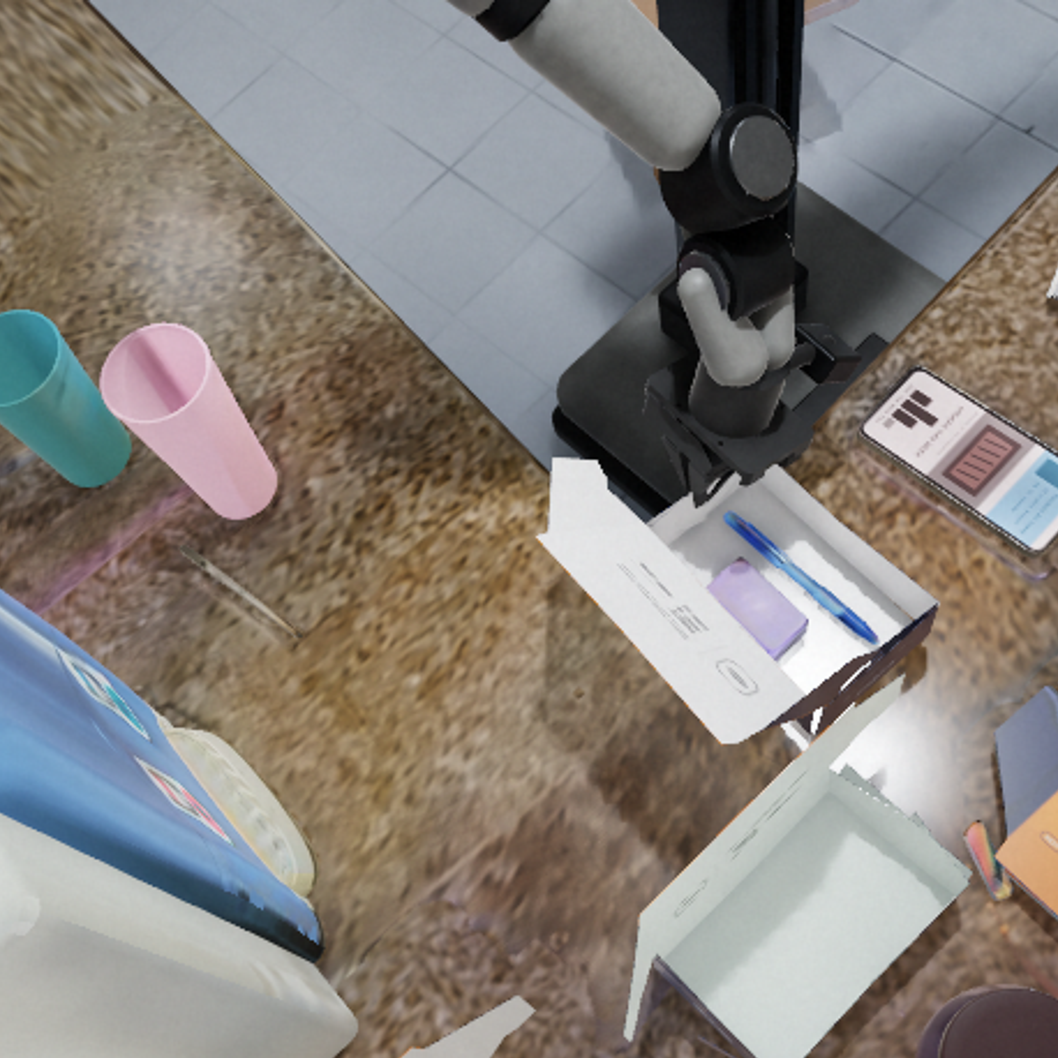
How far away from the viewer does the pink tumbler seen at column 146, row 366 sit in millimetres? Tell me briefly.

Looks like 1018 mm.

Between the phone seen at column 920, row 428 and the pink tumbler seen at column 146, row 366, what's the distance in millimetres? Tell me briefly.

Around 578 mm, point to point.

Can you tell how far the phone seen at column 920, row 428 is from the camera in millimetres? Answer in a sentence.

It's 1038 mm away.

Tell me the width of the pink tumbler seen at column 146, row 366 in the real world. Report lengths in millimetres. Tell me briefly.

About 72 mm.

